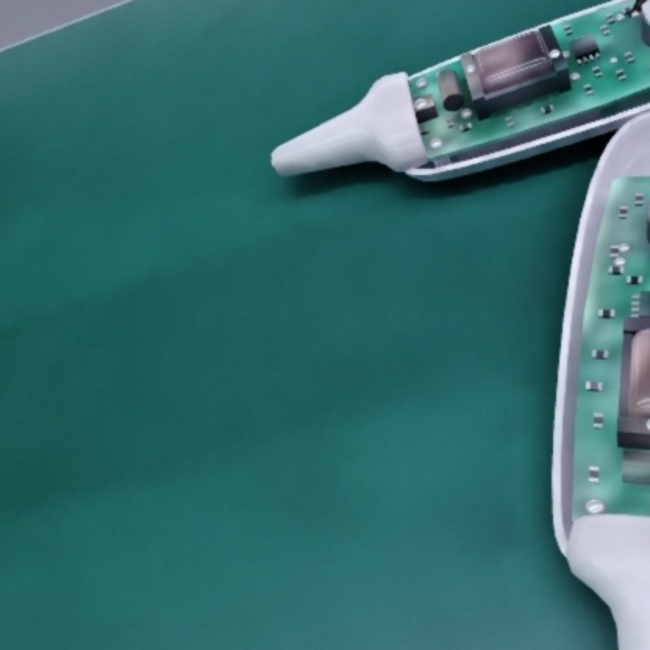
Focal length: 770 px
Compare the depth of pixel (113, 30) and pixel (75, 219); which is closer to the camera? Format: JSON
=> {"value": "pixel (75, 219)"}
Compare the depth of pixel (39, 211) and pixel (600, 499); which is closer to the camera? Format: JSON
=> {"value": "pixel (600, 499)"}
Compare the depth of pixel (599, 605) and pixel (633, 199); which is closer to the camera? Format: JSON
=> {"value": "pixel (599, 605)"}
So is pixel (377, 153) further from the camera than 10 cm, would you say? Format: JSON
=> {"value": true}
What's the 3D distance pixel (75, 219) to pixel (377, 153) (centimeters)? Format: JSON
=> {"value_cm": 8.5}
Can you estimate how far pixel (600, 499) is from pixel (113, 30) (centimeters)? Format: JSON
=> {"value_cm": 21.1}
